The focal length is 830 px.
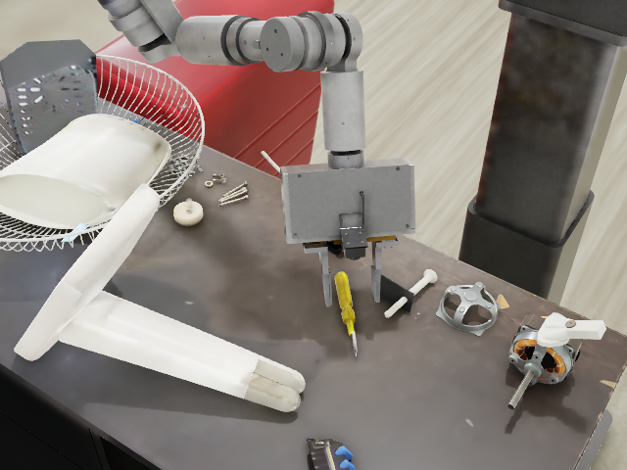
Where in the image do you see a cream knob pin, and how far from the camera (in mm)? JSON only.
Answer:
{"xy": [393, 290], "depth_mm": 1066}

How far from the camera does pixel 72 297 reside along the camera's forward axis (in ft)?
2.780

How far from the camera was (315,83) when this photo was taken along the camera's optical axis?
6.311ft

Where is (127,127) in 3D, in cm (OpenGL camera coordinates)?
(-26.5, 15.3, -119.4)

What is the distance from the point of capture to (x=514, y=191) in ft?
4.044

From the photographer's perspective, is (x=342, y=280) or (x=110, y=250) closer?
(x=110, y=250)

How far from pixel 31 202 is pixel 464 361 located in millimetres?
630

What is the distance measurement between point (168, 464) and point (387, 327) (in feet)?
1.040

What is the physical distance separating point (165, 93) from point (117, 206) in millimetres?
451

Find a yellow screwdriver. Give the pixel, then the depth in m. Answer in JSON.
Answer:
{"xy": [344, 288], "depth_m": 1.076}

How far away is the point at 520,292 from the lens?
43.05 inches

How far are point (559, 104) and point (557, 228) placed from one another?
0.214 metres

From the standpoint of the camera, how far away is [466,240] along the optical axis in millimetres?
1339

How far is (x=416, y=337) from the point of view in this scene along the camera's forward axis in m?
1.039

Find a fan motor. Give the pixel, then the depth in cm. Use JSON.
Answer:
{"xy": [549, 359], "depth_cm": 96.5}

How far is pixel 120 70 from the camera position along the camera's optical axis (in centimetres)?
154.6

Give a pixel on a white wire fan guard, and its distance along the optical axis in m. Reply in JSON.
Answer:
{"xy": [73, 234], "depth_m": 1.036}

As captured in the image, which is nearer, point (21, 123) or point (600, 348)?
point (600, 348)

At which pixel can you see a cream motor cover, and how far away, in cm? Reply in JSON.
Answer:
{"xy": [56, 184], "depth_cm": 119.7}

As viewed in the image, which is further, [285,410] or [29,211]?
[29,211]

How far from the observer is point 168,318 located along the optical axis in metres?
0.953

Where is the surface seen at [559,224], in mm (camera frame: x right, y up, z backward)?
(365, 15, -1227)
